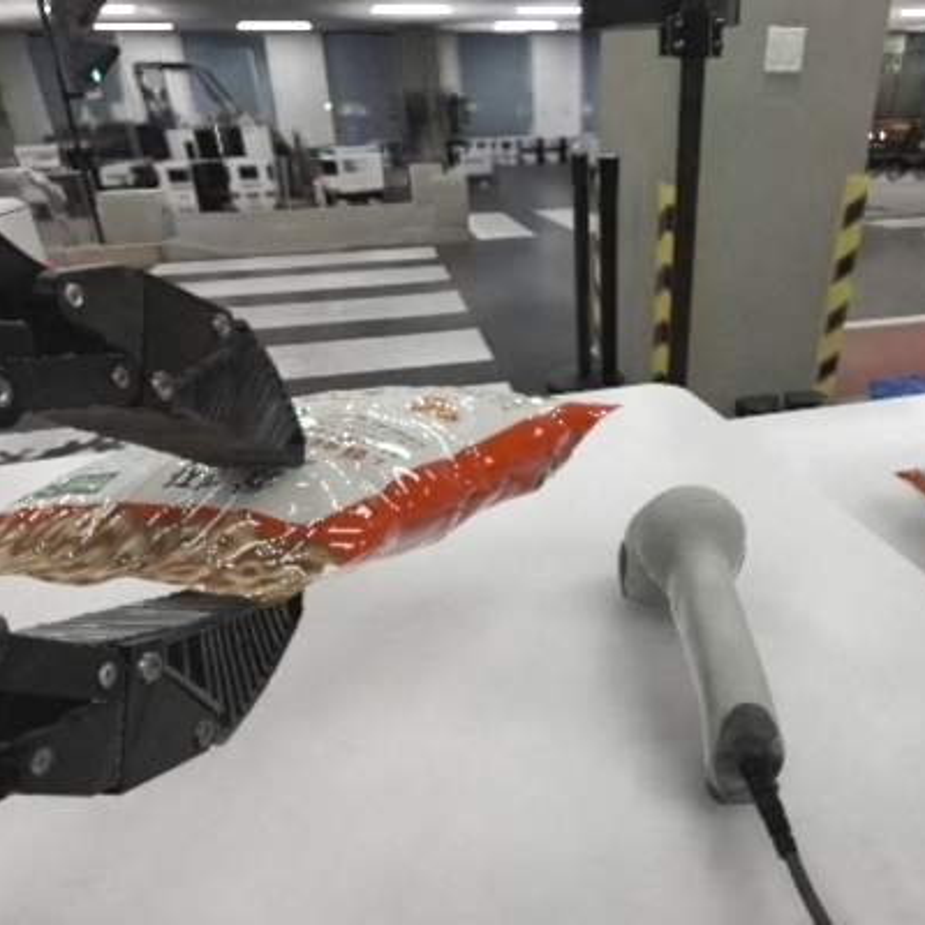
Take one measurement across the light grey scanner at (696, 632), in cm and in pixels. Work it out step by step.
Actual size ≈ 14.3 cm
Edge pixels: (670, 488), (728, 806)
Size in pixels = √((728 - 670)² + (806 - 488)²) = 323 px
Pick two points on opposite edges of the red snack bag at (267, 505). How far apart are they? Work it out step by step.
Actual size ≈ 20.4 cm
Edge pixels: (28, 575), (617, 404)
Size in pixels = √((617 - 28)² + (575 - 404)²) = 613 px
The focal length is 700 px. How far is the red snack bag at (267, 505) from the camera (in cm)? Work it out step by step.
Distance = focal length · actual size / size in pixels = 700 · 20.4 / 613 = 23.3 cm
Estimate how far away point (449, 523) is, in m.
0.209
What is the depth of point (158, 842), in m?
0.283
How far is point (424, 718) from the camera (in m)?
0.338
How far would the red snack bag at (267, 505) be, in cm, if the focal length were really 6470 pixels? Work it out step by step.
Distance = focal length · actual size / size in pixels = 6470 · 20.4 / 613 = 215.3 cm
